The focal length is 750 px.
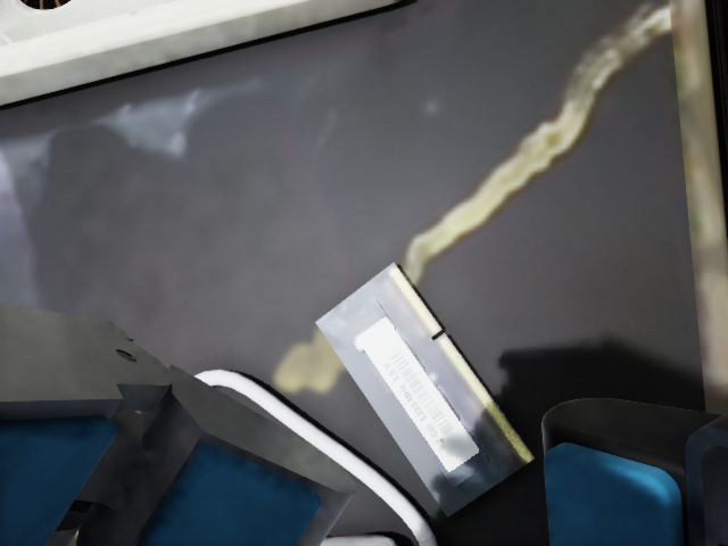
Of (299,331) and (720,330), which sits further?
(299,331)

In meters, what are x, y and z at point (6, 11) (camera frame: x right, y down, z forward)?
(-0.115, -0.084, 0.243)

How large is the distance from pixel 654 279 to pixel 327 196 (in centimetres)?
9.7

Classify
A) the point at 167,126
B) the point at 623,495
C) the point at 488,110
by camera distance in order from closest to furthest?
the point at 623,495
the point at 488,110
the point at 167,126

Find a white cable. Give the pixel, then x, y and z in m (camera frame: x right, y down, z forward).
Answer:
(346, 461), at (-0.005, 0.054, 0.217)

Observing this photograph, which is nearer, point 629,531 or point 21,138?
point 629,531

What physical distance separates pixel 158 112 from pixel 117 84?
0.062ft

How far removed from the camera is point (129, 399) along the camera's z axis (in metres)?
0.09

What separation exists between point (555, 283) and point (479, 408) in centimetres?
4.1

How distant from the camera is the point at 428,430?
8.41 inches

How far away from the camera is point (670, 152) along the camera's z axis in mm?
204

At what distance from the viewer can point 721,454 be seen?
8.7 centimetres

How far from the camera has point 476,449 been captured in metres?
0.21

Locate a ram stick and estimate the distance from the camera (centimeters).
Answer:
(428, 432), 21.4 centimeters

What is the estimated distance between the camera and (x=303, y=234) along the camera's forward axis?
232 mm

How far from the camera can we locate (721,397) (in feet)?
0.65

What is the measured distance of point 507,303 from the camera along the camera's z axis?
214mm

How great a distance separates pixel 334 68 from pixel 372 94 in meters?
0.01

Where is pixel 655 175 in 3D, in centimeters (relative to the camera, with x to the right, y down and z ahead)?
(7.9, -2.6, 20.5)
